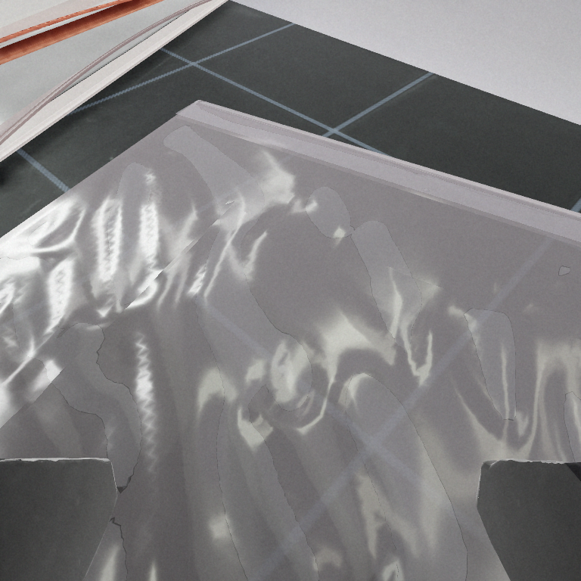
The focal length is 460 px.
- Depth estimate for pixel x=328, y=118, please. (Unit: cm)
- 22.5cm from the camera.
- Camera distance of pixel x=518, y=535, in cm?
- Its depth is about 8.5cm.
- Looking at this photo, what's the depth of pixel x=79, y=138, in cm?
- I'd say 21.3cm.
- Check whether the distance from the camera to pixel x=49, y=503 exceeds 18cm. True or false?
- False.
